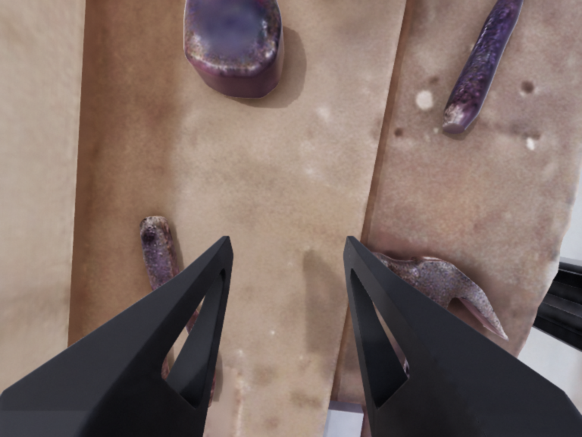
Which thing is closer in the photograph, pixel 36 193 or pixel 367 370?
pixel 367 370

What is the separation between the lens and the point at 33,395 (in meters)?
0.040

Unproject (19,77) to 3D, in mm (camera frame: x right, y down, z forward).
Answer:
(-151, -78, 129)

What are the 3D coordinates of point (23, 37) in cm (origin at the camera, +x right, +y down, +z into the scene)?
(-14.8, -10.0, 12.9)

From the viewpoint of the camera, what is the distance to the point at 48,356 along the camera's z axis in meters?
0.162

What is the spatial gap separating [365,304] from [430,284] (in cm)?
12.0

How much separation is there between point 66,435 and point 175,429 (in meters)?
0.038

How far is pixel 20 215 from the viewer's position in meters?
0.136

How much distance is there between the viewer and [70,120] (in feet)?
0.522

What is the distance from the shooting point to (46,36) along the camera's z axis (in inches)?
5.49

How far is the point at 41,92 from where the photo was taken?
140 millimetres

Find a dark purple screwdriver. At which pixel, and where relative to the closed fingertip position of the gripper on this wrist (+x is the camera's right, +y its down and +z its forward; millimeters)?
(469, 89), offset (138, -111, 65)

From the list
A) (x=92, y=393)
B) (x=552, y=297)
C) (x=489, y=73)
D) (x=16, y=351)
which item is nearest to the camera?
(x=92, y=393)

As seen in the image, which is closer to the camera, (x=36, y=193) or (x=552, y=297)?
(x=36, y=193)

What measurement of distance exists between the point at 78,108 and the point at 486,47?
1.005 ft

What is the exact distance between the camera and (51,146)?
0.149m

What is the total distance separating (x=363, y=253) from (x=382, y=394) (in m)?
0.049

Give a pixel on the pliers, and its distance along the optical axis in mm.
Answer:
(155,232), 180 mm

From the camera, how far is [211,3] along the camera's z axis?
0.476 feet
